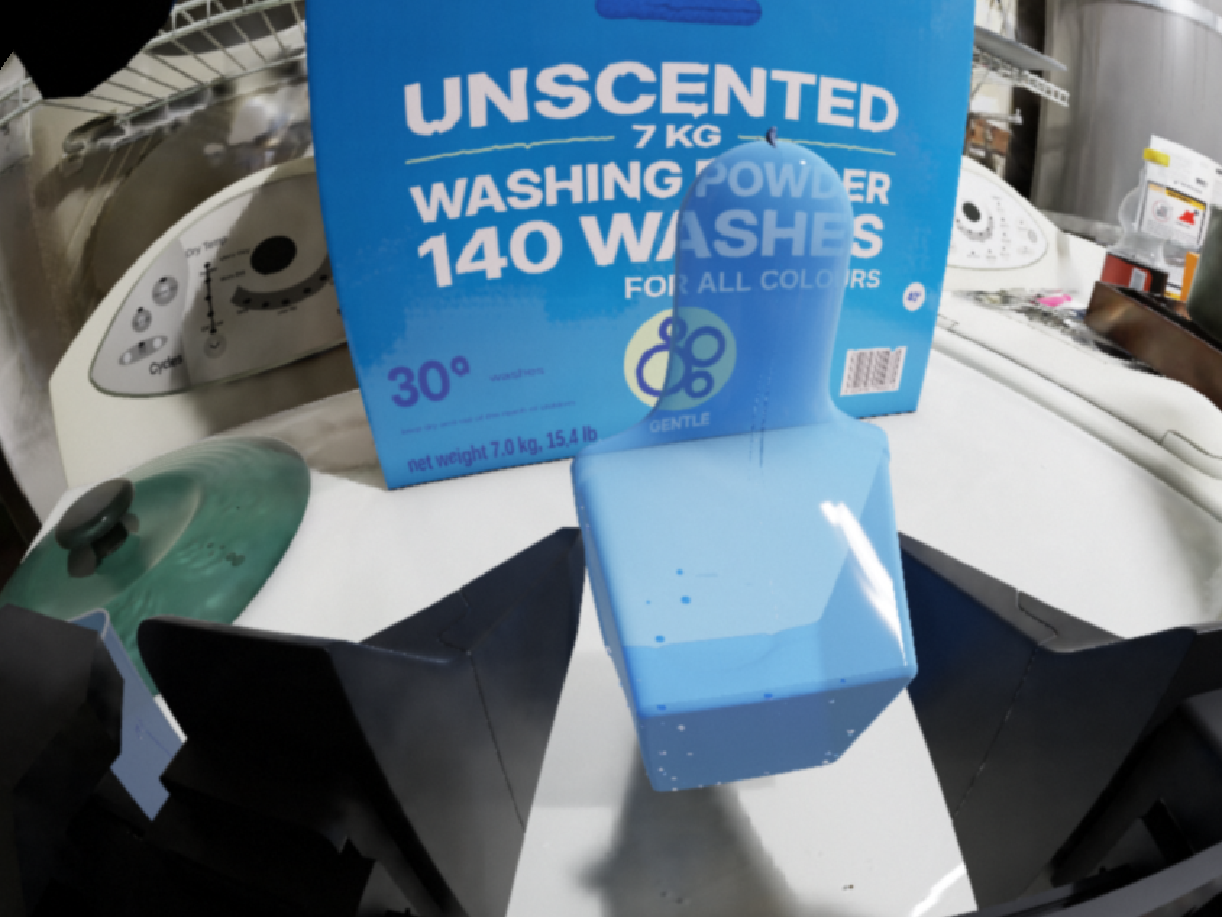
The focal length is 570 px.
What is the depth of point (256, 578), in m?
0.181
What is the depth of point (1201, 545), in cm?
21.5
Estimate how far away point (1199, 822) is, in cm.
3.4
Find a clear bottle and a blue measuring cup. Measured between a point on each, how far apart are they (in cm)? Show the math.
Clear bottle: at (1145, 264), depth ≈ 51.7 cm
Blue measuring cup: at (688, 580), depth ≈ 8.5 cm
Offset across the image ≈ 66.2 cm
Depth offset = 51.7 − 8.5 = 43.2 cm
Distance = √(offset across the image² + depth offset²) = √(66.2² + 43.2²) = 79.0 cm
